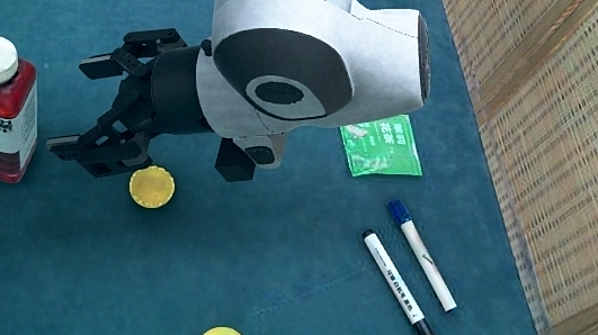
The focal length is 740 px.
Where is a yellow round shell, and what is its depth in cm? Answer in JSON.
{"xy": [142, 187], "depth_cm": 80.0}
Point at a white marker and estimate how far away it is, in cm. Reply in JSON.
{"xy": [425, 259], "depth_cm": 84.4}
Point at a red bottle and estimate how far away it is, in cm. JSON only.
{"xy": [7, 155], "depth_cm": 70.8}
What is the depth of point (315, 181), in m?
0.872
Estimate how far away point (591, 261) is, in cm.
121.1
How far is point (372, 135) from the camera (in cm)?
92.4
